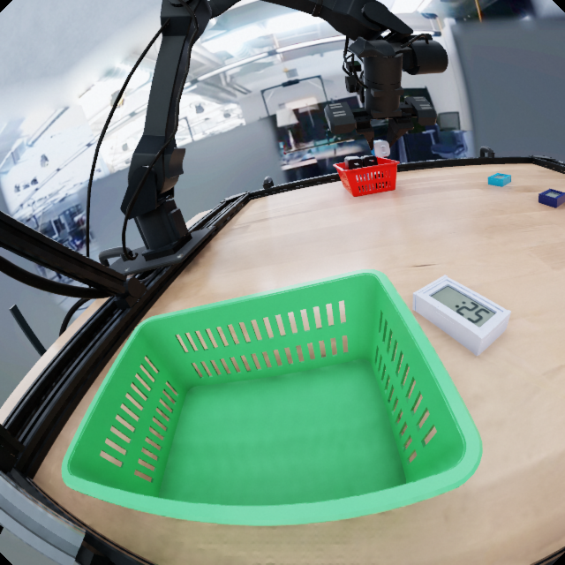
distance between pixel [392, 178] and the green basket at [264, 459]:
47.9 centimetres.
pixel [395, 301] depth from viewpoint:
10.5 centimetres.
spatial distance the red basket at [386, 165] to pixel [395, 301]:
40.6 centimetres.
estimated depth of the green basket at [264, 459]:
10.9 centimetres.
the red basket at [386, 165] depth value:
42.2 centimetres.
nearer the camera, pixel [335, 299] or pixel [392, 178]:
Pixel [335, 299].
